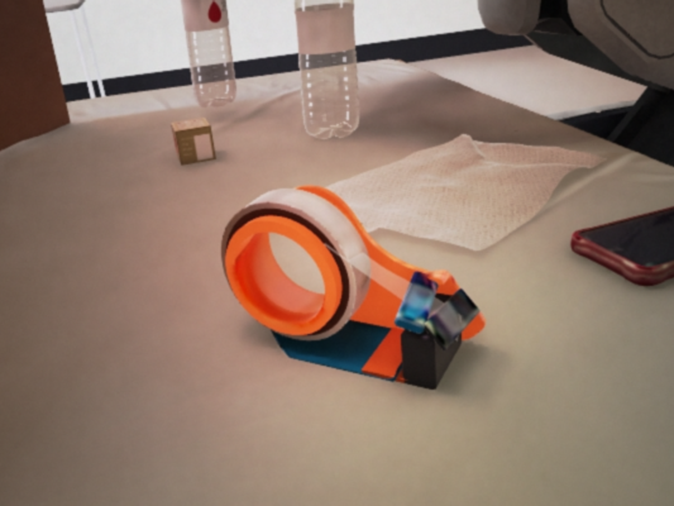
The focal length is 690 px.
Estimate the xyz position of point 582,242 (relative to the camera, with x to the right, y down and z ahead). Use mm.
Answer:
(181, -8, 516)

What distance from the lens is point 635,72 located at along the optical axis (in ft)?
2.85

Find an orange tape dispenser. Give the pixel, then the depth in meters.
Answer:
(377, 323), 0.451 meters

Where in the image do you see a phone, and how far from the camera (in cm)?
[673,230], 52.4 cm

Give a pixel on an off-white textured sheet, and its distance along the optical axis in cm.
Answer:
(488, 180), 67.2 cm

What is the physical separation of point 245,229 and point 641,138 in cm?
94.3

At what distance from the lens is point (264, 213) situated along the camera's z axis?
0.41 metres

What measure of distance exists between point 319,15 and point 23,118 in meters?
0.46

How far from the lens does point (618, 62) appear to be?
862 millimetres

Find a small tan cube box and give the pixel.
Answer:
[199,135]

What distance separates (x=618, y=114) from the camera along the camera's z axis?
1.21 meters

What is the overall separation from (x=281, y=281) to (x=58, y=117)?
2.348 ft

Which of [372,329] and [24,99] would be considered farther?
[24,99]

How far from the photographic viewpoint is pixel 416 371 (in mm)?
390

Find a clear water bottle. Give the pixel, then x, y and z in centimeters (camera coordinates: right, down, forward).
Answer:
[320,61], at (-2.0, -22.6, 81.2)

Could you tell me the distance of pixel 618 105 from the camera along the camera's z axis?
4.103ft

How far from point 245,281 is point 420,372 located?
12.5 centimetres

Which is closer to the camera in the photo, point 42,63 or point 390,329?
point 390,329

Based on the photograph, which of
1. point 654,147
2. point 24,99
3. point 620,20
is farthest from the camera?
point 654,147

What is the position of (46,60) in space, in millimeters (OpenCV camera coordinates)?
(-424, -281, 992)

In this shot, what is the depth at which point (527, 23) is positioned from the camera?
0.87 meters

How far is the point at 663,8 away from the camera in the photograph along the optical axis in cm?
82.8
